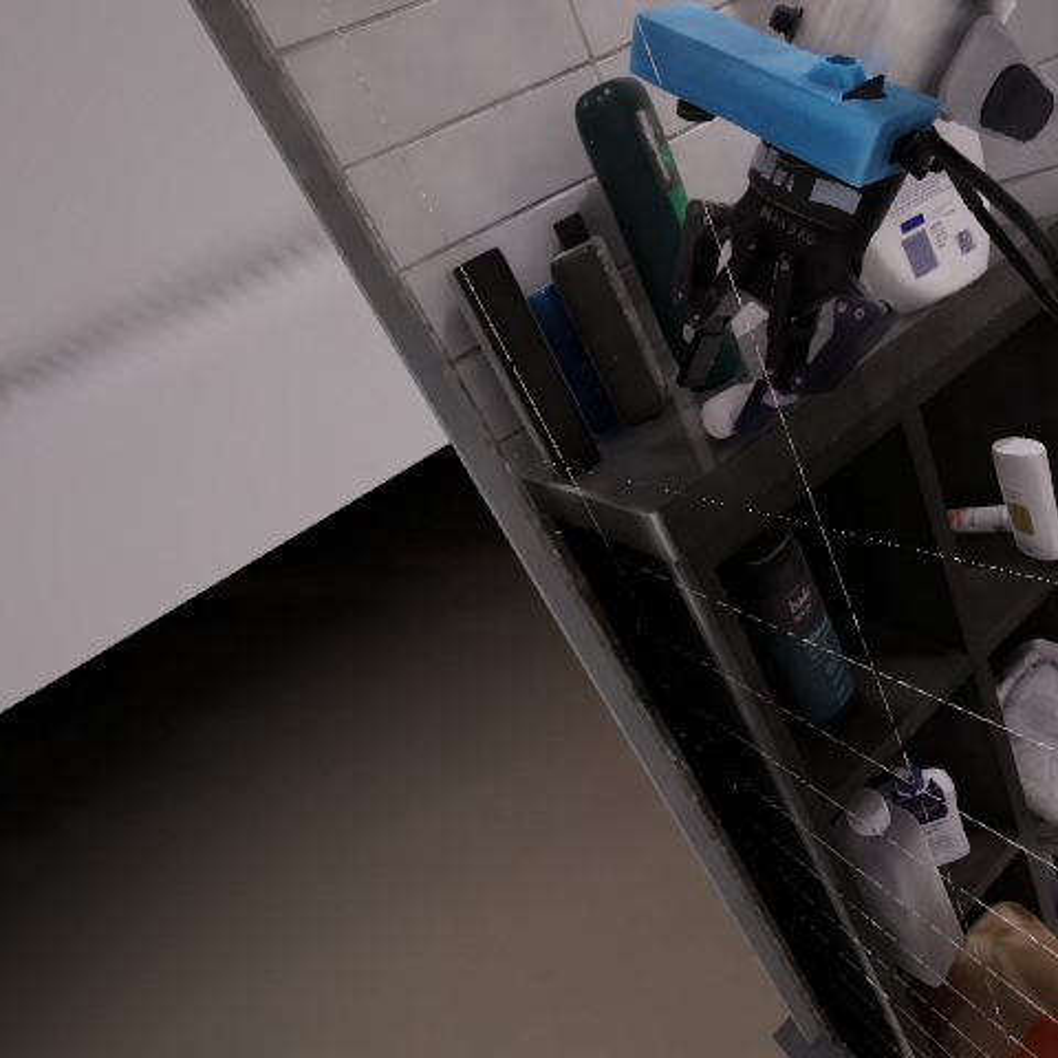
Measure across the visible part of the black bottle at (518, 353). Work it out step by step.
Real span ~ 14.3 cm
Edges: (470, 258), (566, 449)
Span in the image = sqrt((566 - 470)**2 + (449 - 258)**2) = 214 px
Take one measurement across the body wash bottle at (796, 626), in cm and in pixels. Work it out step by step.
Real span ~ 6.5 cm
Edges: (753, 645), (826, 614)
Span in the image = sqrt((826 - 753)**2 + (645 - 614)**2) = 79 px
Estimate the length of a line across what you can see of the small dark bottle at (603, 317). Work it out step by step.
Real span ~ 16.8 cm
Edges: (561, 220), (649, 420)
Span in the image = sqrt((649 - 561)**2 + (420 - 220)**2) = 219 px
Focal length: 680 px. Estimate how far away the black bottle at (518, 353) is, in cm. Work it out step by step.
Depth = focal length * real span / span in the image = 680 * 14.3 / 214 = 45.4 cm
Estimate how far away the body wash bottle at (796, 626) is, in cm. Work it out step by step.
Depth = focal length * real span / span in the image = 680 * 6.5 / 79 = 55.9 cm
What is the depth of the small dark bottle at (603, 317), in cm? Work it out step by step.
Depth = focal length * real span / span in the image = 680 * 16.8 / 219 = 52.2 cm
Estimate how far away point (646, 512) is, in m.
0.400
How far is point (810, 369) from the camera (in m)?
0.363
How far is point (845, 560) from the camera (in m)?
0.647
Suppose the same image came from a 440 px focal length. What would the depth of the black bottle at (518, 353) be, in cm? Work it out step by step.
Depth = focal length * real span / span in the image = 440 * 14.3 / 214 = 29.4 cm
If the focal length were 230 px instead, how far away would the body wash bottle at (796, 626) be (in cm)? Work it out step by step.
Depth = focal length * real span / span in the image = 230 * 6.5 / 79 = 18.9 cm
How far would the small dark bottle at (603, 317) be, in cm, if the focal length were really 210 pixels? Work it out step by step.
Depth = focal length * real span / span in the image = 210 * 16.8 / 219 = 16.1 cm
